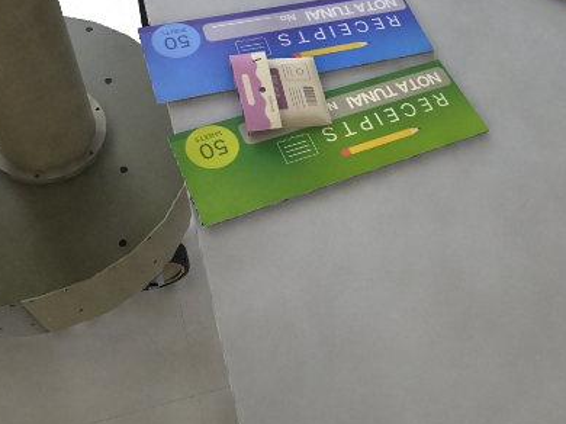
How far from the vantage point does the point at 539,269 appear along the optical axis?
456 millimetres

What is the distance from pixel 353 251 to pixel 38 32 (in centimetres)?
46.9

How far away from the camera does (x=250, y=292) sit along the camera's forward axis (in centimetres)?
41.8

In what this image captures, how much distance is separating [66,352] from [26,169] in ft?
1.364

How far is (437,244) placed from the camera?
1.493ft

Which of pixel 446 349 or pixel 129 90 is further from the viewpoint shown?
pixel 129 90

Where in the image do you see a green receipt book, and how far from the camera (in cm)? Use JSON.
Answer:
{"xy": [425, 124], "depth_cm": 50.6}

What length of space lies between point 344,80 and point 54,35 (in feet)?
1.262

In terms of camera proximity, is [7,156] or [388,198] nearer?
[388,198]

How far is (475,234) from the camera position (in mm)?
464

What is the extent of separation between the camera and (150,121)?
0.929 metres

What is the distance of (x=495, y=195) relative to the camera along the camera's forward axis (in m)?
0.484

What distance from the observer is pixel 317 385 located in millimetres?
392

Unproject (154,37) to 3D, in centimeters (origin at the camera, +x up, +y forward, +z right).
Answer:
(16.7, 51.7, -12.3)

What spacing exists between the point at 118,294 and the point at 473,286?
24.78 inches

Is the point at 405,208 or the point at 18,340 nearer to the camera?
the point at 405,208

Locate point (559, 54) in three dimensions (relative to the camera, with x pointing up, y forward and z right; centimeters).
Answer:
(16.7, 57.6, 29.4)

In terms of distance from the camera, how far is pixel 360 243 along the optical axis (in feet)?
1.468
